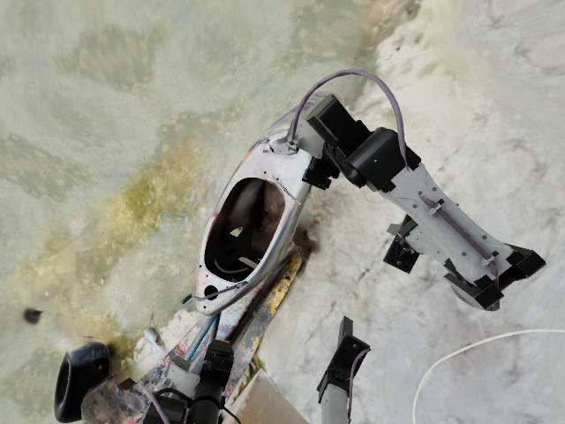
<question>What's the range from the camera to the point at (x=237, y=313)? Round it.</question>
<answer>131 centimeters</answer>
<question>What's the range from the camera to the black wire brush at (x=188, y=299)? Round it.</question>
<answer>91 centimeters</answer>
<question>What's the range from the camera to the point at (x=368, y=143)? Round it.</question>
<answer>37 centimeters</answer>
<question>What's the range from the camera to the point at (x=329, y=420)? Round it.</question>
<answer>58 centimeters</answer>
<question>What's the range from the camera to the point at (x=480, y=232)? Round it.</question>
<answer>34 centimeters</answer>
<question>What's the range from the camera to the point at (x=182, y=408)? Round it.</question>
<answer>48 centimeters</answer>
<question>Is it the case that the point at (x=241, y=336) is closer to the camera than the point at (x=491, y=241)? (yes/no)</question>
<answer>no</answer>
